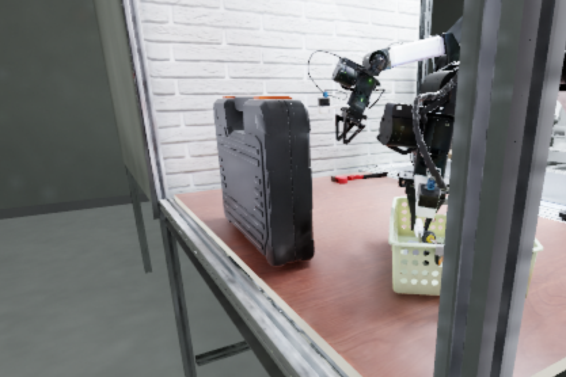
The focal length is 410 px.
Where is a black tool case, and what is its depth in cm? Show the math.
Location: (277, 181)
Edges: (261, 96), (266, 260)
Size in the image = √((266 − 261)² + (260 − 96)²) = 164 px
True size ≈ 27.2 cm
Depth = focal length × true size ÷ size in the image = 410 × 27.2 ÷ 164 = 68.0 cm
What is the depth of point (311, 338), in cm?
54.1
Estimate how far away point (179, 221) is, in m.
1.025
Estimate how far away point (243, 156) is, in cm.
73.6
